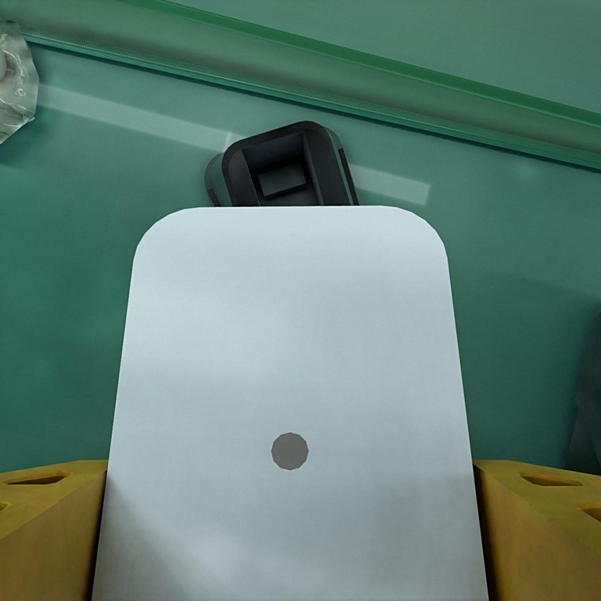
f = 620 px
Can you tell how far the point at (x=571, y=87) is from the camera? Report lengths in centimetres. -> Roughly 20.2 centimetres
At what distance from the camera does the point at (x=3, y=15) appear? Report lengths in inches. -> Roughly 7.6 inches
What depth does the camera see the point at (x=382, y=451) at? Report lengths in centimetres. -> Roughly 7.3 centimetres
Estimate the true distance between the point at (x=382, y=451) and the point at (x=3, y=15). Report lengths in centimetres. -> Roughly 18.8 centimetres
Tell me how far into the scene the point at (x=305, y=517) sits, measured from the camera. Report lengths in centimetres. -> Roughly 7.0 centimetres
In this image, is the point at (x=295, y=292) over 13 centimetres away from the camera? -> No
